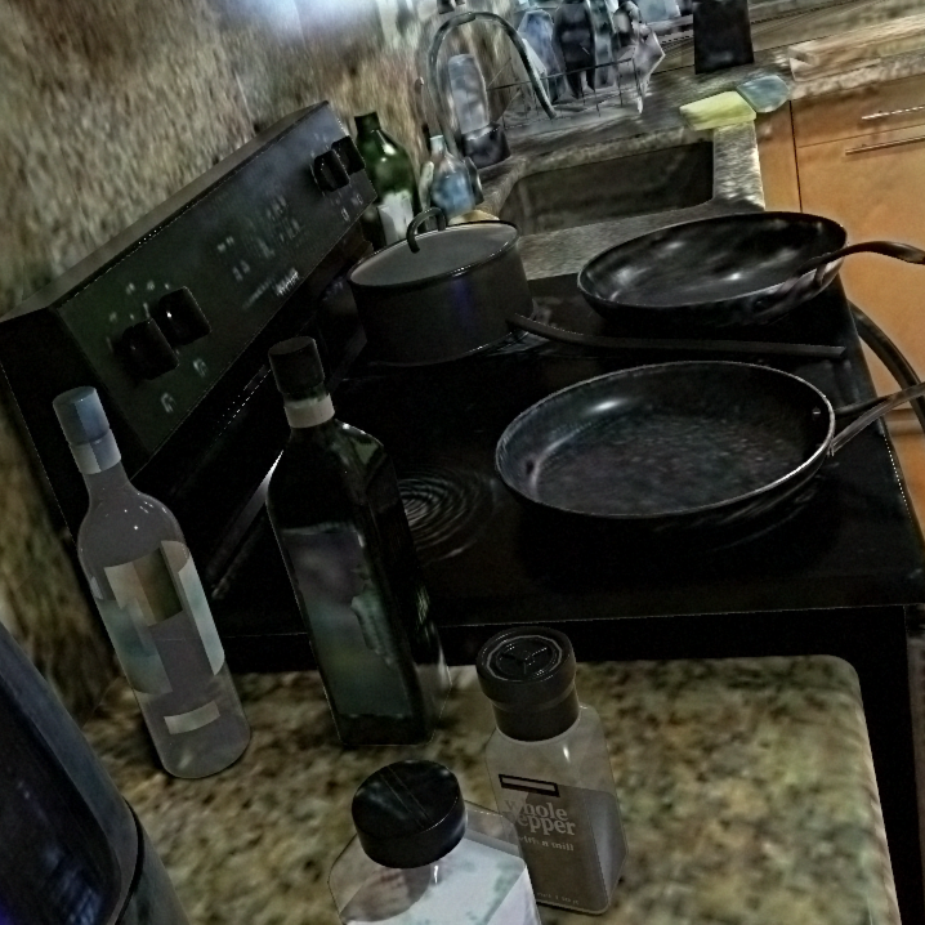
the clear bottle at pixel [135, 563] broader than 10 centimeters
No
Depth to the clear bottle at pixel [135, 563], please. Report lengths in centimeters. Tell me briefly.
About 79.0 centimeters from the camera.
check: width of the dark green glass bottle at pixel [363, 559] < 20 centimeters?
Yes
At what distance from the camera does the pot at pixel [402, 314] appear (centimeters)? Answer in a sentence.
It's roughly 132.9 centimeters from the lens.
